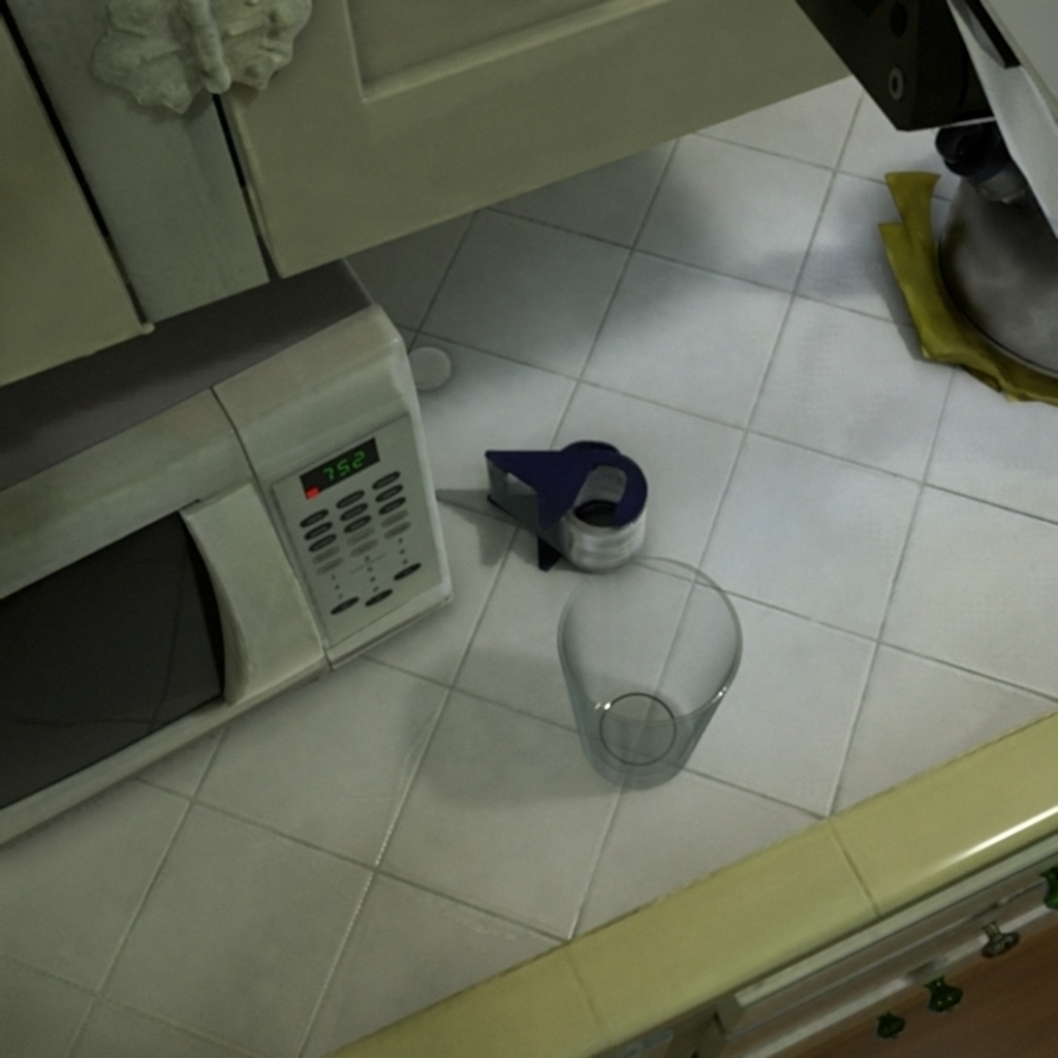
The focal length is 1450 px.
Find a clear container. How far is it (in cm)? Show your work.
Pixel: (631, 627)
Edges: (568, 691), (742, 646)
Apparent size = sqrt((742 - 568)**2 + (691 - 646)**2) = 180 px
Physical size ~ 8.4 cm
Distance = focal length * physical size / apparent size = 1450 * 8.4 / 180 = 67.7 cm
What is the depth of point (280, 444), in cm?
60.7
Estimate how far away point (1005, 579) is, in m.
0.836
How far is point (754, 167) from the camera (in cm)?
98.3
